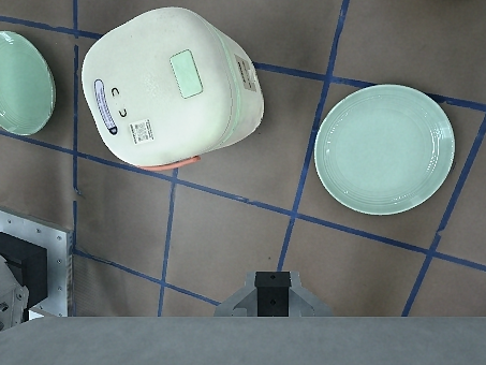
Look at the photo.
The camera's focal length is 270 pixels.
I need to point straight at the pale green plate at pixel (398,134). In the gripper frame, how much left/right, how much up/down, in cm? You'd move 19.7 centimetres to the right and 7.0 centimetres up.
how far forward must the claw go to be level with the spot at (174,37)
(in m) 0.163 metres or so.
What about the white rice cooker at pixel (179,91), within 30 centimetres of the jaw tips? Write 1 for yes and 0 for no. 1
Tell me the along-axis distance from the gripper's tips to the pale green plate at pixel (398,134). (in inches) 11.0 inches ahead.
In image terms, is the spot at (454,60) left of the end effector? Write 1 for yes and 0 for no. 0
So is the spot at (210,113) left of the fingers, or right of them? Left, no doubt.
